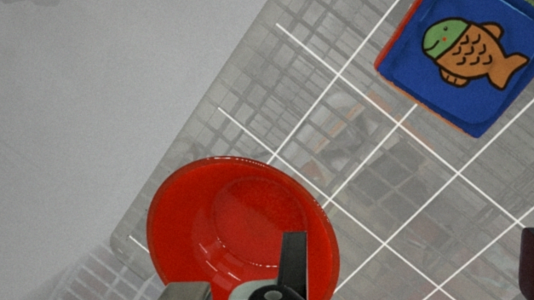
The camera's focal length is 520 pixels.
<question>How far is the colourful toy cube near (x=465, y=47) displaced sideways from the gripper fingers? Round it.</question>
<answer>5 centimetres to the right</answer>
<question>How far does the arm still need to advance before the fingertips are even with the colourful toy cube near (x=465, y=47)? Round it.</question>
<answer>14 centimetres</answer>
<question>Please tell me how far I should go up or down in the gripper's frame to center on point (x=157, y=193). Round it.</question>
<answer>6 centimetres down</answer>
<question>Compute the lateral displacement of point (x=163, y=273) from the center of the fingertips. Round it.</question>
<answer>15 centimetres to the left</answer>
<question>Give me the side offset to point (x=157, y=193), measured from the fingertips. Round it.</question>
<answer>15 centimetres to the left</answer>
